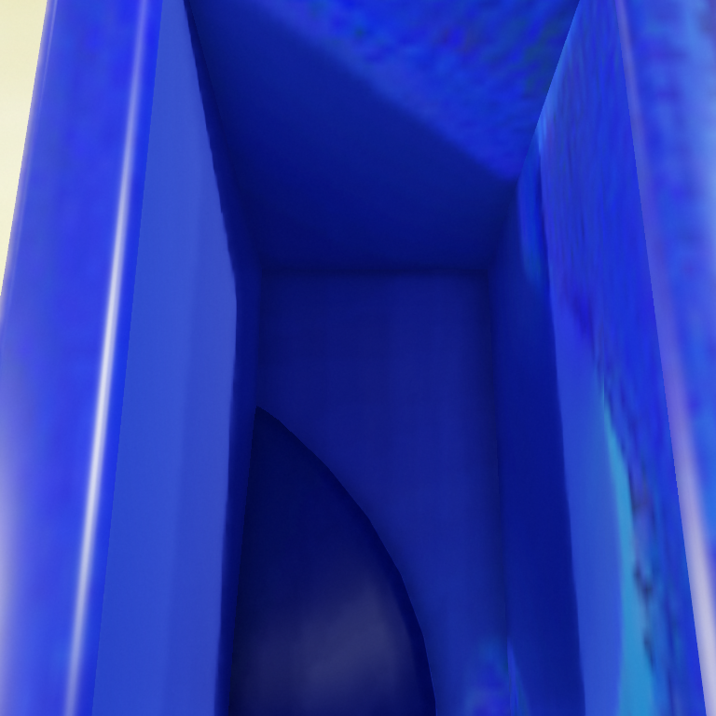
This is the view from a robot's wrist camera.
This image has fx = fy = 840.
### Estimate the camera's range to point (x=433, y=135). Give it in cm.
about 11.8 cm

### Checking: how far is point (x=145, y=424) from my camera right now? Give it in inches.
about 2.9 in

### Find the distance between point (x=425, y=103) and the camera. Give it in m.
about 0.111 m

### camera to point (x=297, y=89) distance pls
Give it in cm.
about 10.9 cm

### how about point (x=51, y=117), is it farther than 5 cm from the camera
yes

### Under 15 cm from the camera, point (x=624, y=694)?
yes

